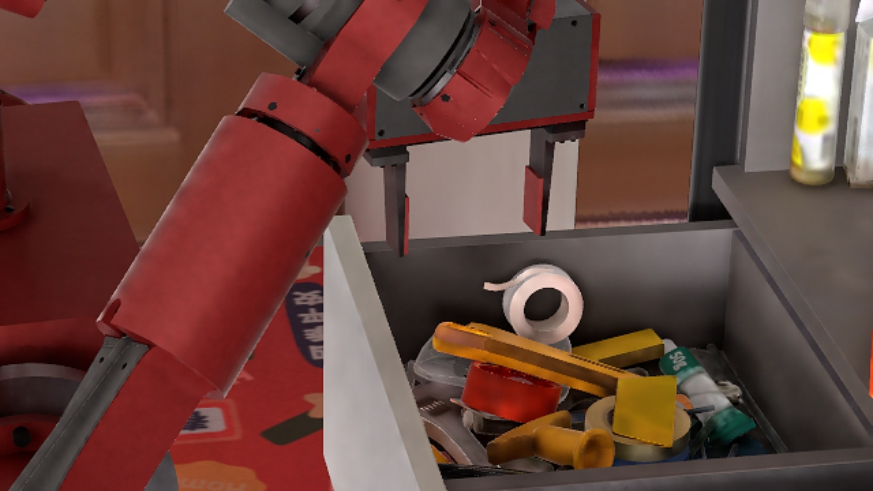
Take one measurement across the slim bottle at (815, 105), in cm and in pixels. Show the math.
Actual size ≈ 3.2 cm
Edges: (796, 104), (840, 108)
Apparent size = √((840 - 796)² + (108 - 104)²) = 44 px
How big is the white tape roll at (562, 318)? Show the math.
Actual size ≈ 5.5 cm
Edges: (508, 321), (570, 278)
Apparent size = √((570 - 508)² + (321 - 278)²) = 75 px
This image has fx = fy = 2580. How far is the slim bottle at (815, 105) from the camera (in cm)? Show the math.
Distance from the camera = focal length · actual size / apparent size = 2580 · 3.2 / 44 = 187.6 cm
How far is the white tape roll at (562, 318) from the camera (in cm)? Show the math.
Distance from the camera = focal length · actual size / apparent size = 2580 · 5.5 / 75 = 189.2 cm
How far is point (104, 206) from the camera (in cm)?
156.2
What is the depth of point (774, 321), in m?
1.85
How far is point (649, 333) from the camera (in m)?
1.95
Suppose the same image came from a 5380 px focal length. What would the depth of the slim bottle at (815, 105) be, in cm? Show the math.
Distance from the camera = focal length · actual size / apparent size = 5380 · 3.2 / 44 = 391.3 cm
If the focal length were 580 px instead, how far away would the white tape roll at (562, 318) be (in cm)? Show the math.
Distance from the camera = focal length · actual size / apparent size = 580 · 5.5 / 75 = 42.5 cm
